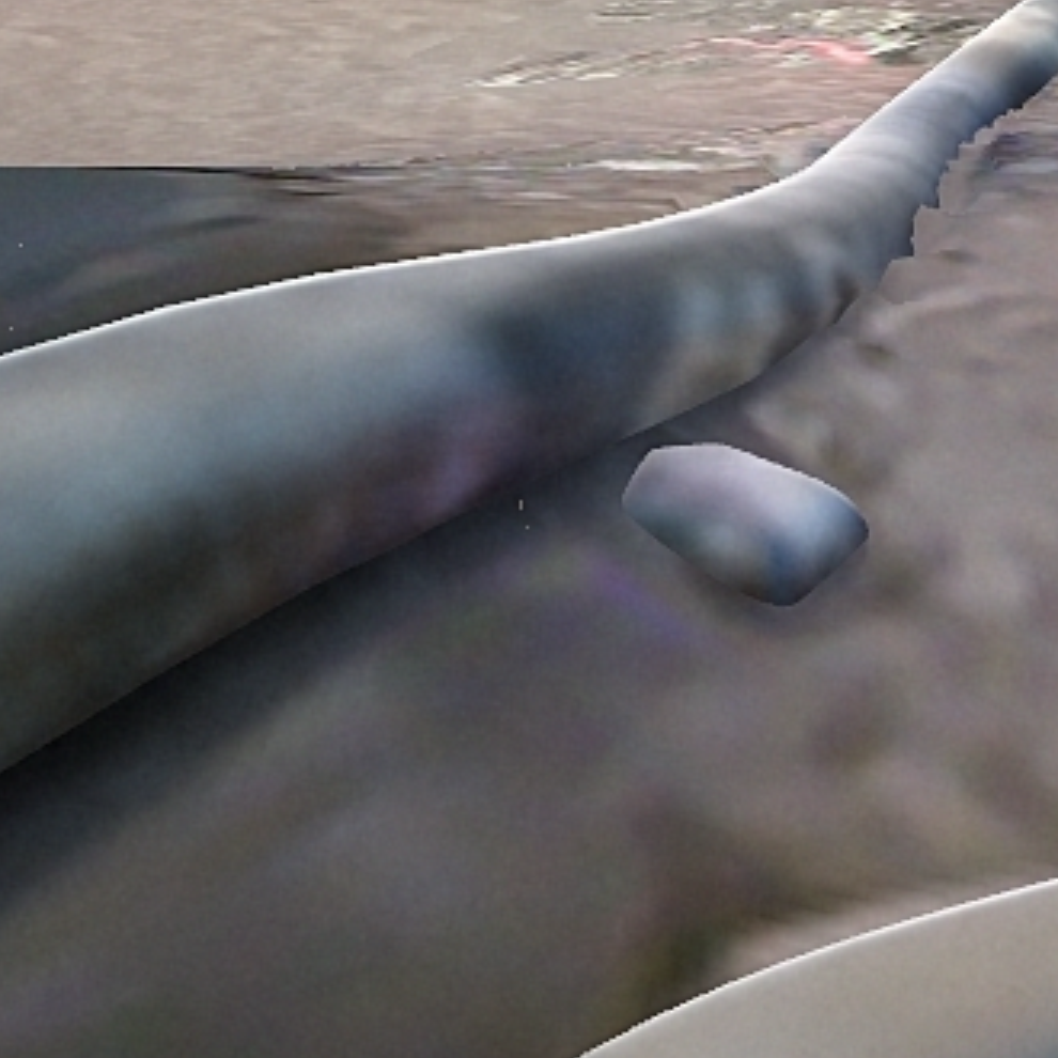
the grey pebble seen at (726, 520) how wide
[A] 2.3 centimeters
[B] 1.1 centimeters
A
